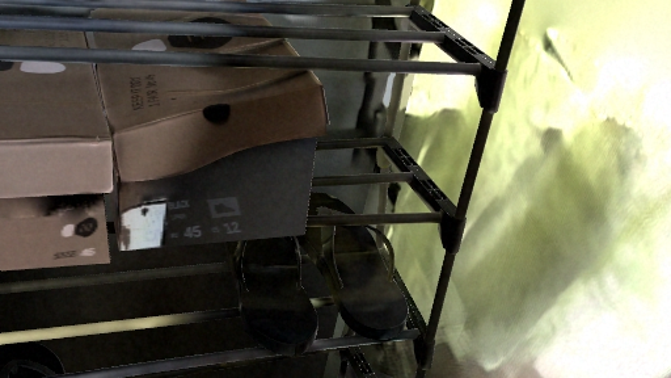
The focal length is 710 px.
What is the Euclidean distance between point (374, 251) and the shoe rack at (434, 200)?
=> 7.5 in.
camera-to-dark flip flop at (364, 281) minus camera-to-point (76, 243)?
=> 12.3 in.
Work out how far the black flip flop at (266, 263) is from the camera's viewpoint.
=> 35.5 in.
